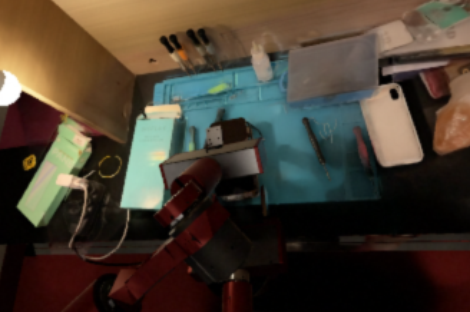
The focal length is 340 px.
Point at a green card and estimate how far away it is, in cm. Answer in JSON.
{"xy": [447, 17], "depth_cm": 62.5}
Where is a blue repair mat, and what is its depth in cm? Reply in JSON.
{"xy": [268, 105], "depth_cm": 72.4}
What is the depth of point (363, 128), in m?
0.647
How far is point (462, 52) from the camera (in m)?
0.617
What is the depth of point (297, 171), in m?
0.659
